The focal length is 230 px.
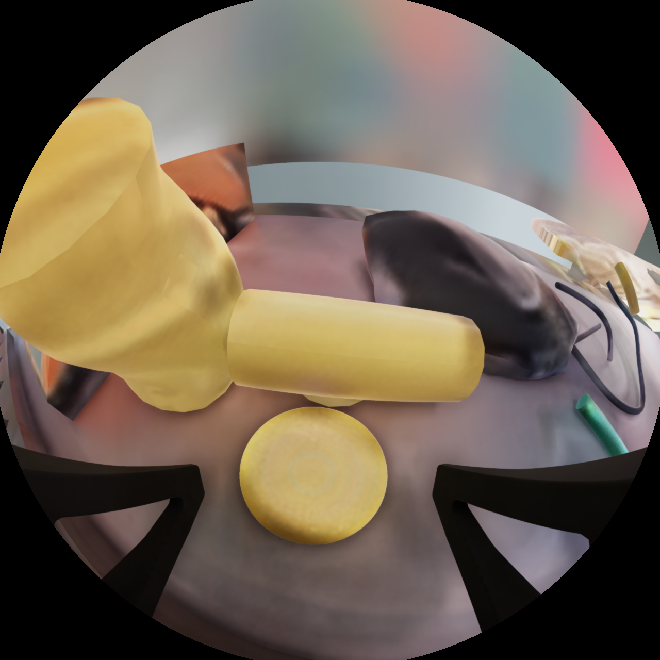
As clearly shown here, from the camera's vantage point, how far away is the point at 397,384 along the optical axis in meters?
0.076

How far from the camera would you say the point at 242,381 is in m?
0.077

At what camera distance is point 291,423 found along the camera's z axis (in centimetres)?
8.8

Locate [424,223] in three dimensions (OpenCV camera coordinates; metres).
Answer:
(0.066, -0.074, 0.142)

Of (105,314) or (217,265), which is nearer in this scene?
(105,314)

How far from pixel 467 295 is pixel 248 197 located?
274 mm

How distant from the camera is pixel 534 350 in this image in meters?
0.101

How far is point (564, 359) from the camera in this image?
0.105m

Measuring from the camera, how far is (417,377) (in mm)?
75

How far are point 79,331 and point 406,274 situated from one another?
0.503 ft

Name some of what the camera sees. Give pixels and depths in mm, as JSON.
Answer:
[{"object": "green rod", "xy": [584, 400], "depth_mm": 82}, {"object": "small yellow disc", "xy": [324, 484], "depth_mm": 71}, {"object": "yellow cylinder", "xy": [438, 359], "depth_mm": 74}]

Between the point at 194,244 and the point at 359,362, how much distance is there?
2.52 inches

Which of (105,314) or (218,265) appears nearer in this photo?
(105,314)

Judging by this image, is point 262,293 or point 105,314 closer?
point 105,314

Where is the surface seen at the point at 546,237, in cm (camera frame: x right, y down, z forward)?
(41.7, -17.7, 28.6)

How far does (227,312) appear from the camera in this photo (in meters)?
0.085

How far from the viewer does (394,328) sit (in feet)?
0.248
